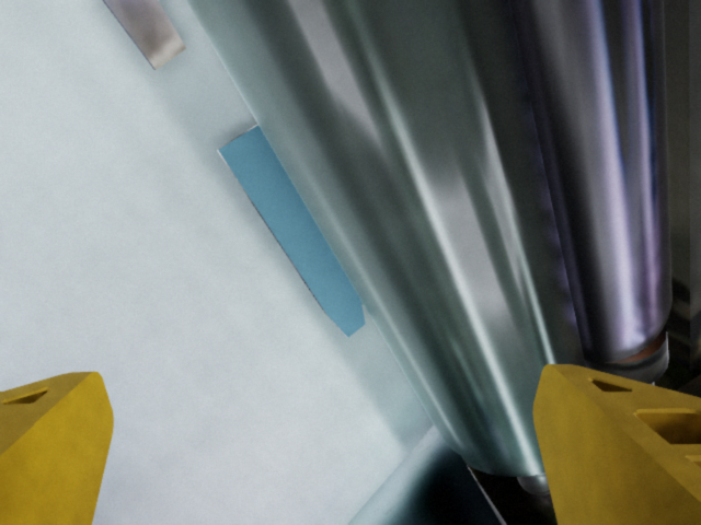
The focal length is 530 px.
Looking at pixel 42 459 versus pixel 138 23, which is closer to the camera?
pixel 42 459

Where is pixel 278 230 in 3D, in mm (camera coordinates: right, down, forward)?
(-27, -12, 197)

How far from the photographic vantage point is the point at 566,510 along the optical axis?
88 mm

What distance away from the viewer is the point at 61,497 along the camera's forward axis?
7.9cm

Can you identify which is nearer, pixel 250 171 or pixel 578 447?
pixel 578 447

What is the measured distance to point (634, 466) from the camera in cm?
6.8

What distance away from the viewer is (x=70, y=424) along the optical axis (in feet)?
0.270

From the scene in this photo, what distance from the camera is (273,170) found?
188 millimetres

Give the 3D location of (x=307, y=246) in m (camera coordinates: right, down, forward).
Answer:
(-0.017, -0.006, 0.207)

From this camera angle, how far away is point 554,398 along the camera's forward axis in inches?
3.66

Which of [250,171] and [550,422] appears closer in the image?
[550,422]

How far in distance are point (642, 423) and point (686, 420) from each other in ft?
0.034

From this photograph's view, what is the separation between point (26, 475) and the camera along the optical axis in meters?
0.070

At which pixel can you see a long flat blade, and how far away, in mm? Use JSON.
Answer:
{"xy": [145, 35], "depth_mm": 149}

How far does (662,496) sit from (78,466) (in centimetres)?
8.4

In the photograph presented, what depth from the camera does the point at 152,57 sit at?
152 mm
